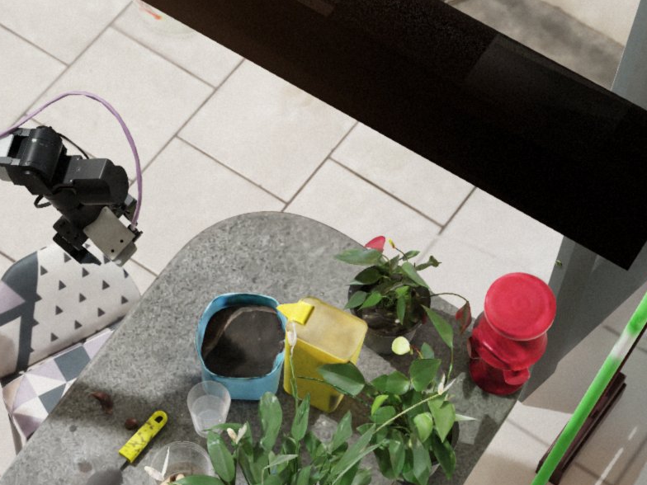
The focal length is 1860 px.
The segment joining the spot at [111, 213] and the red anthurium located at [386, 285] has a length of 0.50 meters.
The spot at [451, 49] sits 1.12 meters from the camera.
The spot at [439, 85] is at a depth of 1.12 meters.
